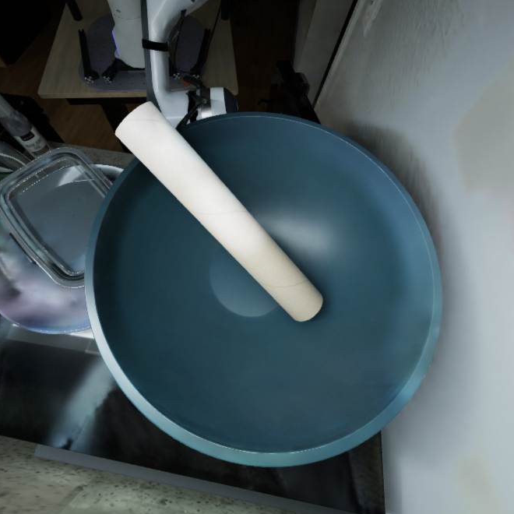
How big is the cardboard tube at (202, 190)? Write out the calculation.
Physical size ≈ 26.0 cm
Edges: (129, 114), (318, 310)
Size in pixels = √((318 − 129)² + (310 − 114)²) = 272 px
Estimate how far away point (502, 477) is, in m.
0.18
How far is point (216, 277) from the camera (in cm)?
32.6
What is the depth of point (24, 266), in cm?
31.9
